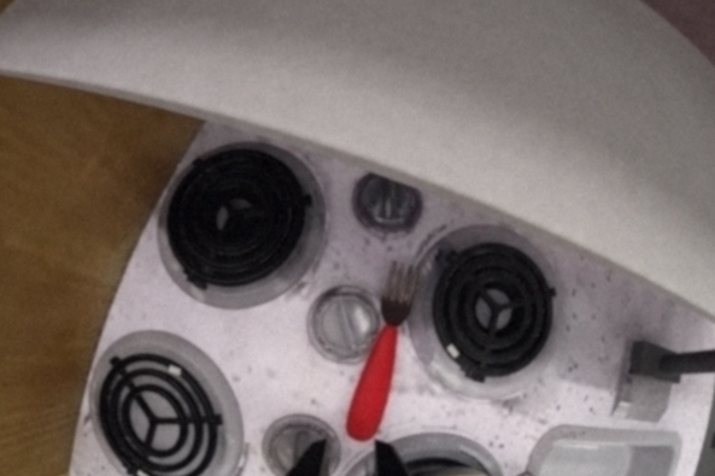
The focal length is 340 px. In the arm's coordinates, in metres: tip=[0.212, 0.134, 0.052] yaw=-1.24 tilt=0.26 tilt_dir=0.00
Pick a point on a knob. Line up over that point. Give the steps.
Knob: at (352, 310)
Where the gripper would land: (345, 426)
Gap right in the image ~ 0.005 m
Gap up in the image ~ 0.080 m
Image right, in the arm's axes = (cos(yaw), sin(yaw)) = (cos(-1.24), sin(-1.24)) = (0.325, -0.946)
Image up, in the arm's axes = (-sin(yaw), cos(yaw)) = (0.946, 0.325)
Move = gap right * image right + gap up * image up = 0.005 * (0.325, -0.946) + 0.080 * (0.946, 0.325) = (0.077, 0.021) m
Target = tip + move = (0.212, 0.134) + (0.077, 0.021) = (0.289, 0.155) m
Length of the move = sqrt(0.077**2 + 0.021**2) = 0.080 m
Lined up before the move (within 0.02 m)? 0.080 >= 0.02, so no
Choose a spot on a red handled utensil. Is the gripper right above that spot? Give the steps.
Red handled utensil: at (370, 388)
Where the gripper would land: (345, 426)
Gap right in the image ~ 0.017 m
Gap up in the image ~ 0.027 m
Image right, in the arm's axes = (cos(yaw), sin(yaw)) = (cos(-1.24), sin(-1.24)) = (0.325, -0.946)
Image up, in the arm's axes = (-sin(yaw), cos(yaw)) = (0.946, 0.325)
Move = gap right * image right + gap up * image up = 0.017 * (0.325, -0.946) + 0.027 * (0.946, 0.325) = (0.031, -0.007) m
Target = tip + move = (0.212, 0.134) + (0.031, -0.007) = (0.243, 0.127) m
Length of the move = sqrt(0.031**2 + (-0.007)**2) = 0.032 m
Lined up (within 0.02 m)? 0.032 >= 0.02, so no
